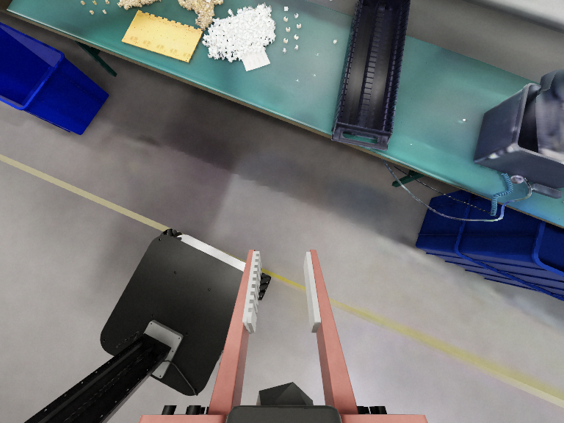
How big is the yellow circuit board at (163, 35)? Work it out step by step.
Real size: about 20.3 cm
Opposite edges: (130, 25), (195, 46)
Apparent size = sqrt((195 - 130)^2 + (46 - 25)^2) = 68 px
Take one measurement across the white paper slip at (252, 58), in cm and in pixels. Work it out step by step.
Real size: about 6.9 cm
Opposite edges: (243, 62), (266, 54)
Apparent size = sqrt((266 - 243)^2 + (62 - 54)^2) = 24 px
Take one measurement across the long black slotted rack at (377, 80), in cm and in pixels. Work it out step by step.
Real size: about 14.6 cm
Opposite edges: (343, 65), (400, 76)
Apparent size = sqrt((400 - 343)^2 + (76 - 65)^2) = 58 px
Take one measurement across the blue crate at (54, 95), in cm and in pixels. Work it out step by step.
Real size: about 41.5 cm
Opposite edges: (28, 113), (58, 50)
Apparent size = sqrt((58 - 28)^2 + (113 - 50)^2) = 70 px
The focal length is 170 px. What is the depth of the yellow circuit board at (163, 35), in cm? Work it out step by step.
Distance from the camera = focal length * real size / apparent size = 170 * 20.3 / 68 = 50.8 cm
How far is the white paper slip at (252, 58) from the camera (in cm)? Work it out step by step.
Distance from the camera = focal length * real size / apparent size = 170 * 6.9 / 24 = 48.9 cm
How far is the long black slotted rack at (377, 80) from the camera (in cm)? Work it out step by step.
Distance from the camera = focal length * real size / apparent size = 170 * 14.6 / 58 = 42.8 cm
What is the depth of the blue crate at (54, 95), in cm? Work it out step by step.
Distance from the camera = focal length * real size / apparent size = 170 * 41.5 / 70 = 100.8 cm
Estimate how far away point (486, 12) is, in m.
0.502
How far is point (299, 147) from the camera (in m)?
1.248
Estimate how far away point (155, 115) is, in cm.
128.2
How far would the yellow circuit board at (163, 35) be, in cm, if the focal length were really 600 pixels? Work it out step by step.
Distance from the camera = focal length * real size / apparent size = 600 * 20.3 / 68 = 179.1 cm
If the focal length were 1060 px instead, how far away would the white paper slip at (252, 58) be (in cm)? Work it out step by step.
Distance from the camera = focal length * real size / apparent size = 1060 * 6.9 / 24 = 304.8 cm
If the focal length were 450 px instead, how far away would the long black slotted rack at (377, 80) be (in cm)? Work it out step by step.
Distance from the camera = focal length * real size / apparent size = 450 * 14.6 / 58 = 113.3 cm
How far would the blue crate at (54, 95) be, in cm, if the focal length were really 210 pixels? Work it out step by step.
Distance from the camera = focal length * real size / apparent size = 210 * 41.5 / 70 = 124.5 cm
